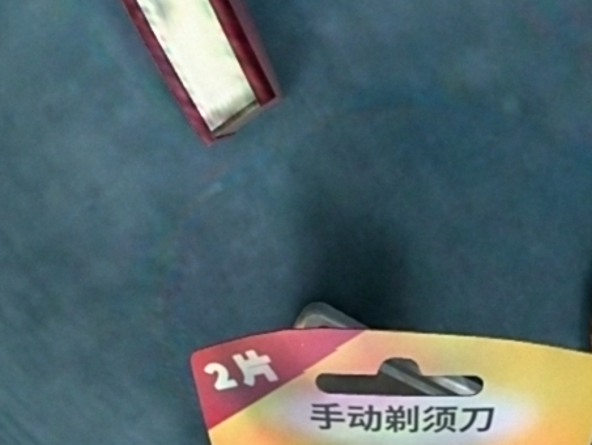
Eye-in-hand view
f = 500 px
Question: How far does the camera sit from the surface at <269, 85>? Answer in cm. Digits only.
Answer: 12.0

Question: camera to the surface at <409, 323> distance pls
Answer in cm. Digits only.
Answer: 16.6

Question: Where along the depth axis is the surface at <501, 266>, counting from the camera? Answer in cm. Digits only.
Answer: 15.3

Question: Camera distance of the surface at <297, 189>? Answer in cm. Digits only.
Answer: 15.9

Question: What's the 3D distance the surface at <501, 266> to the surface at <518, 37>? Answer in cm. Digits only.
Answer: 7.4

